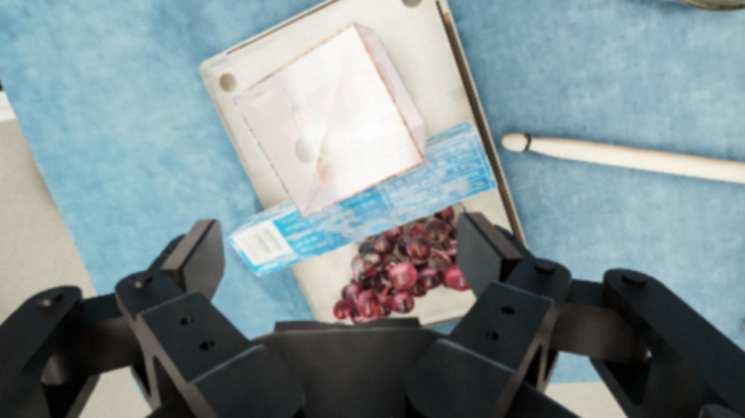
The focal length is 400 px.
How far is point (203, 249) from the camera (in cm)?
12.4
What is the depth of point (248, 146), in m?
0.357
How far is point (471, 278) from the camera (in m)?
0.132
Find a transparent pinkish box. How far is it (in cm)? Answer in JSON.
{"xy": [362, 110], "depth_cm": 21.6}
